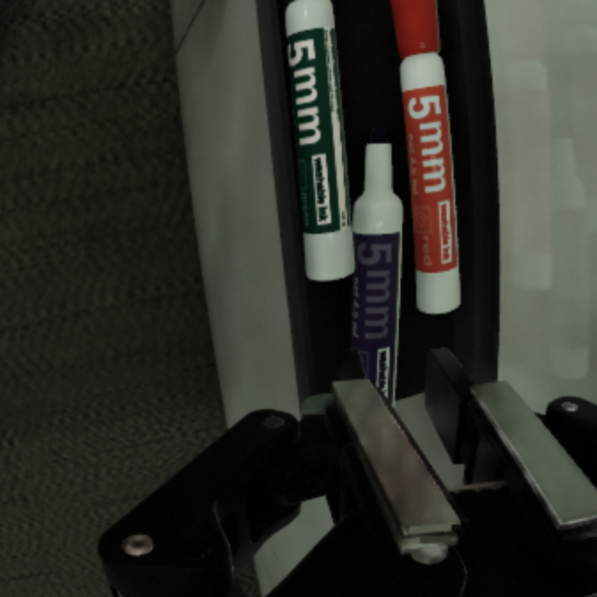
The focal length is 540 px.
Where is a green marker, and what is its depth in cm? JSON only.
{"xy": [328, 195], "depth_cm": 16.5}
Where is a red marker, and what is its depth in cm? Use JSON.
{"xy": [429, 204], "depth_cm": 18.0}
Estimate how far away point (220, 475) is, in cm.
10.2
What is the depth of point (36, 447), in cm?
104.5
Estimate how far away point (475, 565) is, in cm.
7.9
